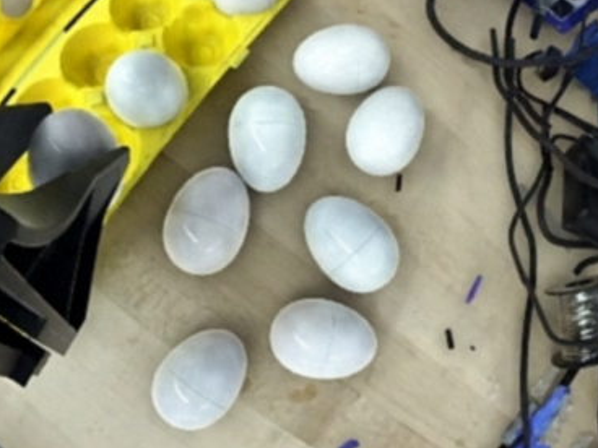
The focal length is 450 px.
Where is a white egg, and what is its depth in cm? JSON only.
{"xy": [322, 336], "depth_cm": 22.3}
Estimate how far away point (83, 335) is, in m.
0.257
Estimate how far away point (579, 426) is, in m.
0.269
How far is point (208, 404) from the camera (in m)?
0.216
